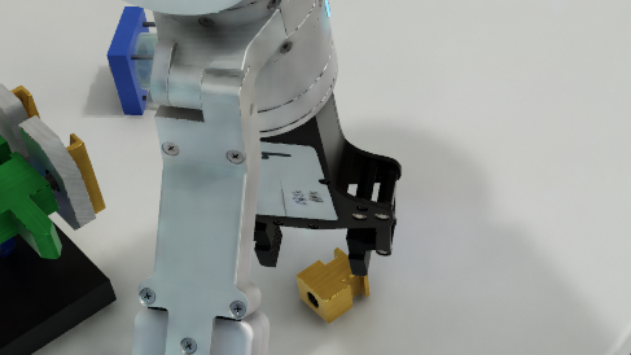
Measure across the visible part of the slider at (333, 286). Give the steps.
Physical size ≈ 2.9 cm
Edge pixels: (316, 261), (349, 309)
Size in pixels = √((349 - 316)² + (309 - 261)²) = 58 px
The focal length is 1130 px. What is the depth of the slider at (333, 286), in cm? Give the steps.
Depth = focal length × physical size / size in pixels = 1130 × 2.9 / 58 = 56.5 cm
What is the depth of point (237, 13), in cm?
34.6
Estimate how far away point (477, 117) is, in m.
0.665
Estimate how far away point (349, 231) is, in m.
0.523
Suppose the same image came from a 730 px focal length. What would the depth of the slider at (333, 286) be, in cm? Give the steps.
Depth = focal length × physical size / size in pixels = 730 × 2.9 / 58 = 36.5 cm
